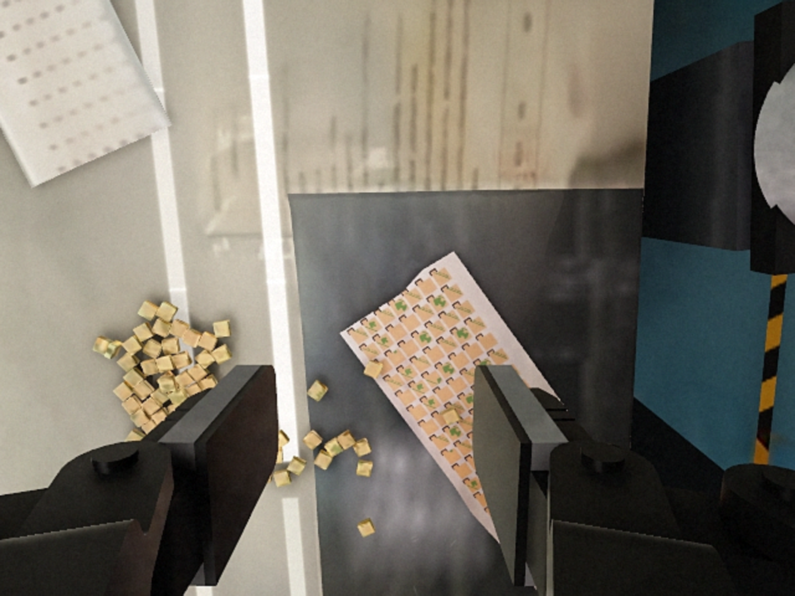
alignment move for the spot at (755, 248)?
That's 26 cm right and 1 cm up.
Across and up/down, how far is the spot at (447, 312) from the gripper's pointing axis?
The gripper should go 4 cm right and 4 cm down.
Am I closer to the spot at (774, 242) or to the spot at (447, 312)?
The answer is the spot at (447, 312).
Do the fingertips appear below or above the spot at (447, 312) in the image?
In the image, the fingertips are below the spot at (447, 312).
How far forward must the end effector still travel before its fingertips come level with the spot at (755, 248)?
Approx. 27 cm.
